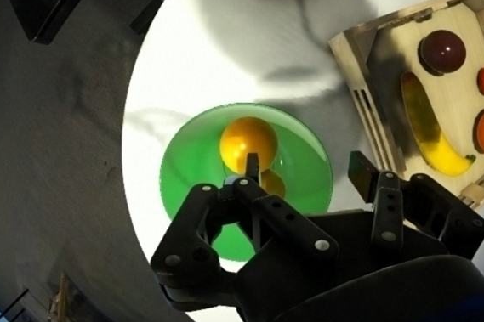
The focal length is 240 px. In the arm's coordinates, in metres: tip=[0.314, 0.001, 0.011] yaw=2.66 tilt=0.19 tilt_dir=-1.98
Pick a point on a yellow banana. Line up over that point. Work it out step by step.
Yellow banana: pixel (436, 144)
Spot straight below the gripper: (289, 139)
Gap right in the picture ≈ 0.182 m
Gap up in the picture ≈ -0.007 m
Picture right, in the arm's axes = (cos(yaw), sin(yaw)) = (cos(2.66), sin(2.66)) = (-0.886, 0.463)
Picture up, in the arm's axes = (-sin(yaw), cos(yaw)) = (-0.463, -0.886)
Move = gap right × picture right + gap up × picture up = 0.182 × (-0.886, 0.463) + (-0.007) × (-0.463, -0.886) = (-0.158, 0.090) m
New position = tip + move = (0.314, 0.001) + (-0.158, 0.090) = (0.156, 0.091) m
Length of the move = √((-0.158)² + 0.090²) = 0.182 m
Lined up to begin with (within 0.02 m)? 0.182 ≥ 0.02, so no
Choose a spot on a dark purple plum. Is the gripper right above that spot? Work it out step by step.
Dark purple plum: pixel (435, 44)
Spot straight below the gripper: (289, 139)
Gap right in the picture ≈ 0.174 m
Gap up in the picture ≈ 0.111 m
Picture right, in the arm's axes = (cos(yaw), sin(yaw)) = (cos(2.66), sin(2.66)) = (-0.886, 0.463)
Picture up, in the arm's axes = (-sin(yaw), cos(yaw)) = (-0.463, -0.886)
Move = gap right × picture right + gap up × picture up = 0.174 × (-0.886, 0.463) + 0.111 × (-0.463, -0.886) = (-0.206, -0.018) m
New position = tip + move = (0.314, 0.001) + (-0.206, -0.018) = (0.108, -0.017) m
Length of the move = √((-0.206)² + (-0.018)²) = 0.207 m
Lined up (within 0.02 m)? 0.207 ≥ 0.02, so no
